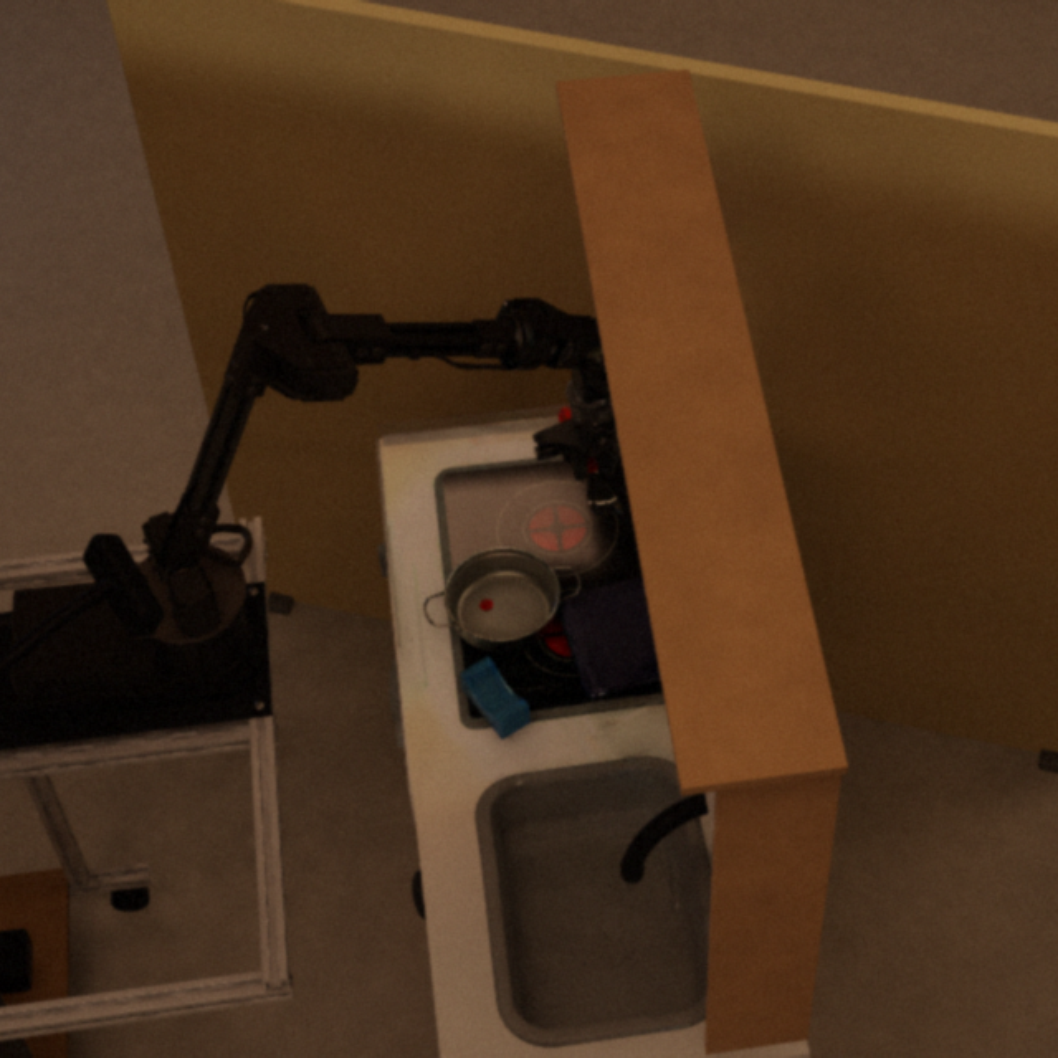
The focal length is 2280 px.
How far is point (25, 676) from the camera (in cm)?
189.1
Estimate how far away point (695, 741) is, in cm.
142.5
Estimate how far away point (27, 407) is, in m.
2.993
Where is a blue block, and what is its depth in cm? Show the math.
Pixel: (475, 681)
Opposite edges: (470, 666), (520, 728)
Span in the image = √((520 - 470)² + (728 - 666)²) = 80 px
Physical span ≈ 6.8 cm
Distance = focal length × physical span / span in the image = 2280 × 6.8 / 80 = 193.8 cm
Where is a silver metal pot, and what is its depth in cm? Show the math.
Pixel: (476, 579)
Opposite edges: (459, 563), (546, 632)
Span in the image = √((546 - 459)² + (632 - 563)²) = 111 px
Physical span ≈ 9.9 cm
Distance = focal length × physical span / span in the image = 2280 × 9.9 / 111 = 203.4 cm
